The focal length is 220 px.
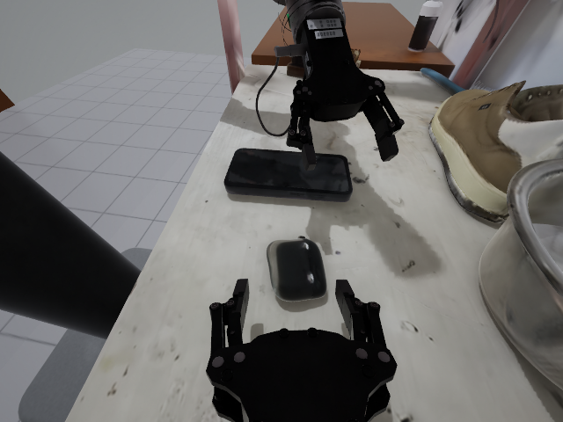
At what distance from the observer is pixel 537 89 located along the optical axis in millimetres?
280

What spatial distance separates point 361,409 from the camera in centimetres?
8.6

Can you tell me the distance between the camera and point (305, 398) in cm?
9.0

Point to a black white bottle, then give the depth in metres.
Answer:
(426,23), 0.590 metres

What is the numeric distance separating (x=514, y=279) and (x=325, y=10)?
286 millimetres

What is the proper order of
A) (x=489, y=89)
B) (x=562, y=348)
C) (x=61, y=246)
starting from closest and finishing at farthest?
(x=562, y=348)
(x=61, y=246)
(x=489, y=89)

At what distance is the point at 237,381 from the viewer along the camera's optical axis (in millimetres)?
97

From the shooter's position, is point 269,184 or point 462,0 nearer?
point 269,184

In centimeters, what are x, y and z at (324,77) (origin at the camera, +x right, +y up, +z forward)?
(4.1, 12.7, 20.7)

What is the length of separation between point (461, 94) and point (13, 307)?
0.71m

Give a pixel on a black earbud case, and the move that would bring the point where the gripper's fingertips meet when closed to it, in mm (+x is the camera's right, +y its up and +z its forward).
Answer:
(304,277), offset (12, 1, 20)

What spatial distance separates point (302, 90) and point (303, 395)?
21.9cm

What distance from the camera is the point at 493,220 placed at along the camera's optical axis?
0.831ft

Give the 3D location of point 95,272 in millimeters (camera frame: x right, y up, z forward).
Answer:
(-266, -87, 311)

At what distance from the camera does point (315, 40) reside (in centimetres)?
21.5

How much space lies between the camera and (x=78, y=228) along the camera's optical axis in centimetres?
29.1

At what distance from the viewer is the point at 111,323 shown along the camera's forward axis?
1.219 feet

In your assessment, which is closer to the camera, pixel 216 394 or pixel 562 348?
pixel 216 394

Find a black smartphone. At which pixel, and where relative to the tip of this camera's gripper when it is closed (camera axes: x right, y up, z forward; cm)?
(327, 180), offset (5.0, 9.9, 10.3)

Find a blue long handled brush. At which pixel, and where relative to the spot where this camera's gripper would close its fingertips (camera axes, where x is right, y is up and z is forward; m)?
(450, 86), offset (0.371, 0.340, 0.313)
